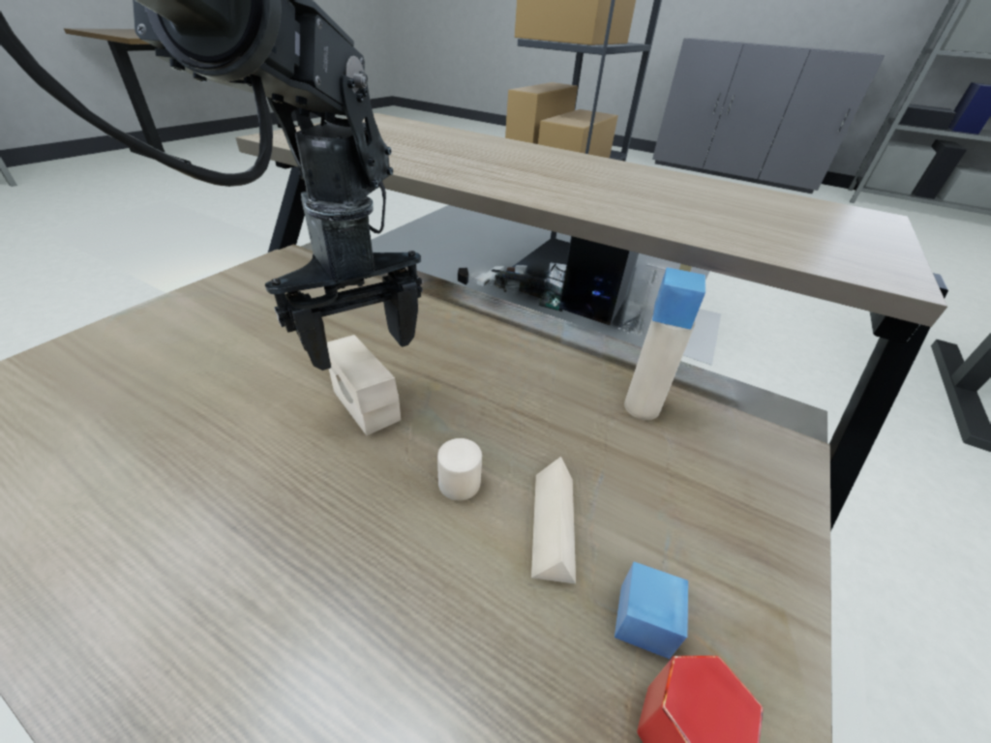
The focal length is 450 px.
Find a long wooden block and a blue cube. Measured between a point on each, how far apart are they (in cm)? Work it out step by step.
Long wooden block: at (368, 393), depth ~ 31.3 cm
Blue cube: at (682, 289), depth ~ 29.8 cm
Offset in the image plane ~ 22.6 cm
Depth offset = 31.3 - 29.8 = 1.5 cm
Distance = sqrt(offset in the image plane**2 + depth offset**2) = sqrt(22.6**2 + 1.5**2) = 22.6 cm
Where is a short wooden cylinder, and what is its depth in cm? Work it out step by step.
Position in the image: (460, 485)
Opposite edges: (459, 438), (459, 500)
Size in pixels = 500 - 438 = 62 px
Physical size ~ 4.1 cm
Distance = focal length * physical size / size in pixels = 450 * 4.1 / 62 = 29.8 cm
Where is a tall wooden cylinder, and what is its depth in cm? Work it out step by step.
Position in the image: (657, 348)
Opposite edges: (638, 359), (675, 373)
Size in pixels = sqrt((675 - 638)**2 + (373 - 359)**2) = 40 px
Physical size ~ 2.9 cm
Distance = focal length * physical size / size in pixels = 450 * 2.9 / 40 = 32.6 cm
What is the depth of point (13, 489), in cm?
28.7
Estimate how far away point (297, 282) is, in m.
0.279
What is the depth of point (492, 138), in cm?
54.8
